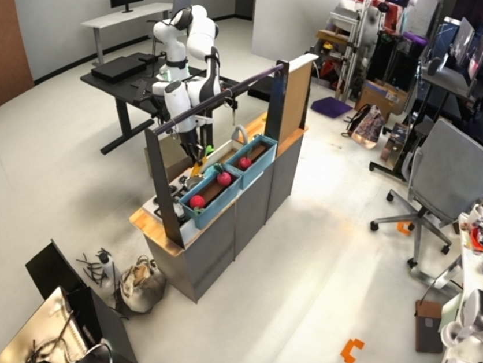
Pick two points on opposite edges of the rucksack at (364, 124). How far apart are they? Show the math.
Physical size ≈ 29.6 cm
Edge pixels: (353, 116), (379, 135)
Size in pixels = √((379 − 353)² + (135 − 116)²) = 32 px
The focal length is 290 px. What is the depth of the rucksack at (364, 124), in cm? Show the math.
Distance = focal length × physical size / size in pixels = 290 × 29.6 / 32 = 268.2 cm
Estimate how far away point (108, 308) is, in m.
1.115
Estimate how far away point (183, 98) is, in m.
0.941
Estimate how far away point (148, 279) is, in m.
1.381
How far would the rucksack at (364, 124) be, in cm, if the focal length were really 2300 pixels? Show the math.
Distance = focal length × physical size / size in pixels = 2300 × 29.6 / 32 = 2127.5 cm
